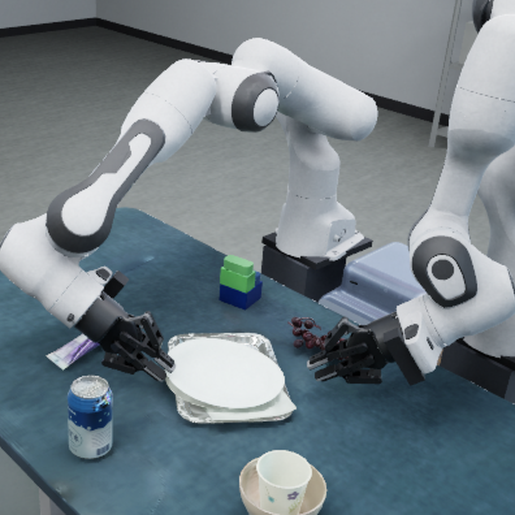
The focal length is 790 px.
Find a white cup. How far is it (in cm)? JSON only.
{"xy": [289, 470], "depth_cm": 111.2}
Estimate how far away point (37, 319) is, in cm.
154.4
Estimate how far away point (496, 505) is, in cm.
114.9
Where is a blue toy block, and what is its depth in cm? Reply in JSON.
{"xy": [247, 299], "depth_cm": 160.2}
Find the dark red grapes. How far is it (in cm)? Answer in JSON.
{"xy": [315, 341], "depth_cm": 145.2}
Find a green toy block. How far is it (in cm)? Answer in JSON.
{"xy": [234, 273], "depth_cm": 158.9}
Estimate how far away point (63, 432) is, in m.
1.25
